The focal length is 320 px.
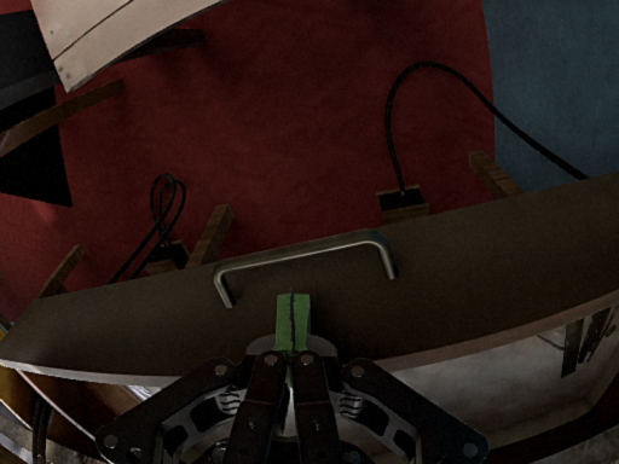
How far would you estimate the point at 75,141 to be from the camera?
0.902m

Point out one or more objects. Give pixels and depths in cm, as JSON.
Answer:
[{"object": "dark flat bar", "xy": [591, 334], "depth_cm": 25.1}, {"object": "dark hose", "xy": [134, 273], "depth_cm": 58.3}, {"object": "black hose", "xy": [392, 91], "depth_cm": 77.4}]

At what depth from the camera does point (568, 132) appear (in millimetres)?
450

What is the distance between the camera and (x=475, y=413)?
0.344 metres

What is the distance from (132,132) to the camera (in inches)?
34.96

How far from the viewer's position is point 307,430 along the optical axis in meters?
0.079

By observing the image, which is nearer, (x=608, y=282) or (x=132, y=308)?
(x=608, y=282)

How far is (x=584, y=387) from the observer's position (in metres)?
0.326

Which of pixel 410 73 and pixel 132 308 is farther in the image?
pixel 410 73

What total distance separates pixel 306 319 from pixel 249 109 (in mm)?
828

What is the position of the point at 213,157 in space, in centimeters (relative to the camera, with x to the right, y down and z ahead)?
(-29.8, -23.0, 94.0)

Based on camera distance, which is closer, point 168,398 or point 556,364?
point 168,398

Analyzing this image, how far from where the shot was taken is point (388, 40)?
28.10 inches

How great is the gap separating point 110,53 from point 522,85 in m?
0.803

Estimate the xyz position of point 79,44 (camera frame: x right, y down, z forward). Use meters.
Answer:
(-0.272, -0.222, 0.261)

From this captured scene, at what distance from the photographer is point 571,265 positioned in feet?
0.418

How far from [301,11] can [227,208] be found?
640 millimetres

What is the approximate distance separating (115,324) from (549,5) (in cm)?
78.0
